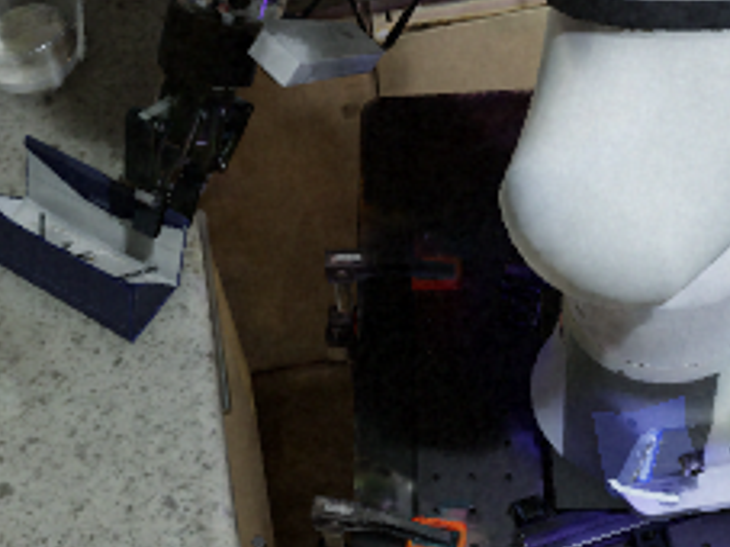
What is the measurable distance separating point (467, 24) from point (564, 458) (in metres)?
0.544

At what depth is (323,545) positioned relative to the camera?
99.4 centimetres

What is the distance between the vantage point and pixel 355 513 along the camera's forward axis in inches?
36.08

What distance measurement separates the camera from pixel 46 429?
1.003 m

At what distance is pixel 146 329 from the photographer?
3.422 feet

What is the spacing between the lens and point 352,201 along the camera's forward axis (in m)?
1.551

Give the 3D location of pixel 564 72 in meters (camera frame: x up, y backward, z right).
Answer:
(0.088, -0.600, 0.086)

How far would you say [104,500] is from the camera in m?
0.970

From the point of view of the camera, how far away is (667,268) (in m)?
0.601

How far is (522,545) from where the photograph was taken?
0.919m

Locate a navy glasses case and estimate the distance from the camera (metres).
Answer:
[59,175], 1.073 metres

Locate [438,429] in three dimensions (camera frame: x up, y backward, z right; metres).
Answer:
(-0.113, -0.979, 0.053)
